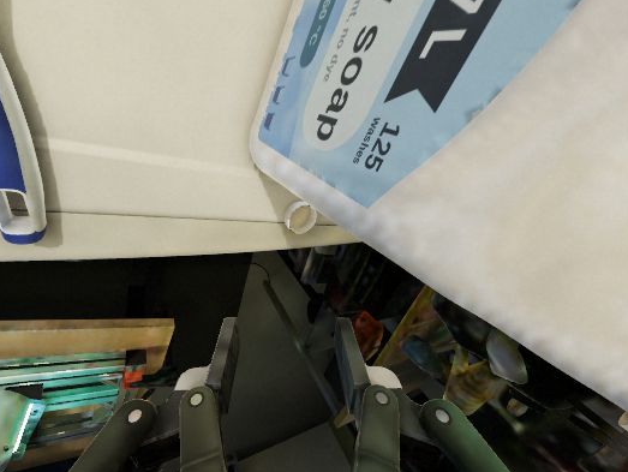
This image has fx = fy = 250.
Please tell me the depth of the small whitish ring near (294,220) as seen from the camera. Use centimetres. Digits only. 27.0
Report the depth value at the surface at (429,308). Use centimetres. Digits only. 82.4
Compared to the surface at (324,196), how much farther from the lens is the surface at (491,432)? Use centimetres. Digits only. 104.1
